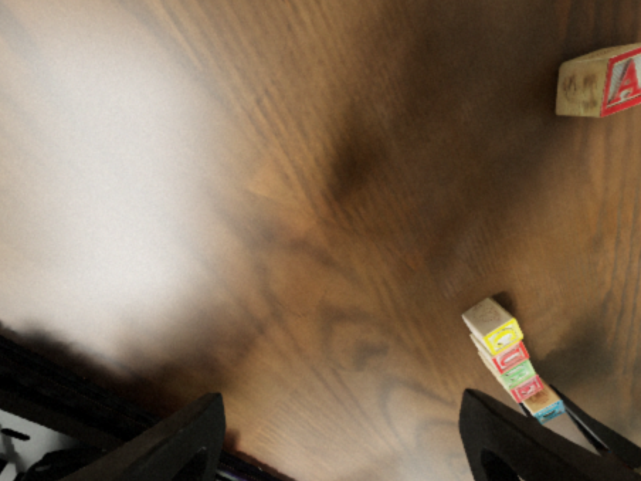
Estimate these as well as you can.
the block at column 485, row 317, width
3.2 cm.
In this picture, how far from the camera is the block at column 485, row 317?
24.7 cm.
